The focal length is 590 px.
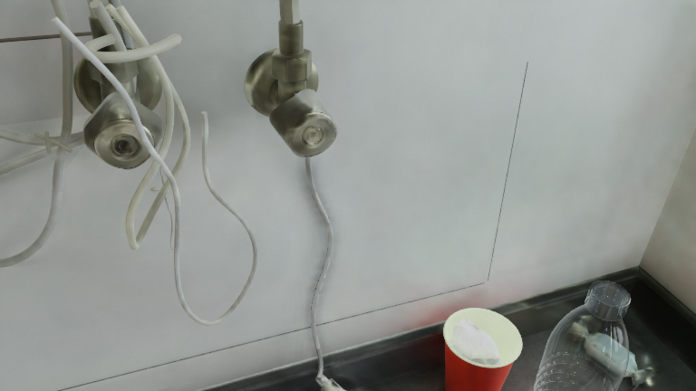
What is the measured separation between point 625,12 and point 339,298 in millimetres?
355

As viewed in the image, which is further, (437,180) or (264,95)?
(437,180)

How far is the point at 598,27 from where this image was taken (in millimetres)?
492

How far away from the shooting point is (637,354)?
0.673 m

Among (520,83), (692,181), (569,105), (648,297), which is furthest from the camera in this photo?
(648,297)

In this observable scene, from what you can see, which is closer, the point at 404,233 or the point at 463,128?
the point at 463,128

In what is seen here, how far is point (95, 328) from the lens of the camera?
0.474 metres

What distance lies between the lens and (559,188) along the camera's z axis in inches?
23.15

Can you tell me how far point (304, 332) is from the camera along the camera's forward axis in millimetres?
568

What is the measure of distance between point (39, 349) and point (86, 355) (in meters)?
0.036

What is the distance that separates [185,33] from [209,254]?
182 millimetres

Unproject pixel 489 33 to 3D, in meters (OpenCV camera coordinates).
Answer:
(0.110, -0.125, 0.456)

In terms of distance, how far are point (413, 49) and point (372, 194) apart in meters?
0.128

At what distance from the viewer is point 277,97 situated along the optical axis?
0.390 m

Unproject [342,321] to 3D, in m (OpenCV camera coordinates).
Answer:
(-0.006, 0.124, 0.579)

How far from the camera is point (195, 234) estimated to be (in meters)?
0.460

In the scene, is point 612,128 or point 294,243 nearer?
point 294,243

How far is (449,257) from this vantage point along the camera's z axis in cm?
58.4

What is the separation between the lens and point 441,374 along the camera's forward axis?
64.2 cm

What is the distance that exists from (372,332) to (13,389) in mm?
324

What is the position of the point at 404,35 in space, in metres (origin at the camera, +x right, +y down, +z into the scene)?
(0.041, -0.117, 0.430)

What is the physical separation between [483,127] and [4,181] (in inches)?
14.37

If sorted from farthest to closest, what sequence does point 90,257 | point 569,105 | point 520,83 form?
point 569,105, point 520,83, point 90,257
